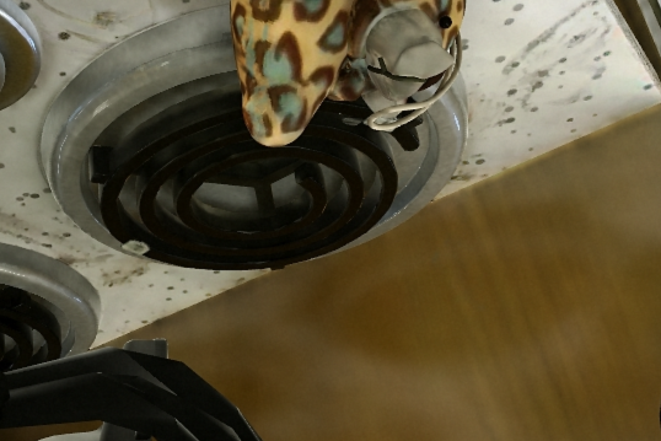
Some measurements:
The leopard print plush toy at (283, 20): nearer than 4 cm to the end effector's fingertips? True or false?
False
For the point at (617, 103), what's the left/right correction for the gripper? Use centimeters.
Right: 9.5 cm
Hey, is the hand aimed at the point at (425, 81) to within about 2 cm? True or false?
False
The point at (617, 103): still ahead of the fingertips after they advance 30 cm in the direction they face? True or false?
False
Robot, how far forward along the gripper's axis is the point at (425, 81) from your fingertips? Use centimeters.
Approximately 5.7 cm
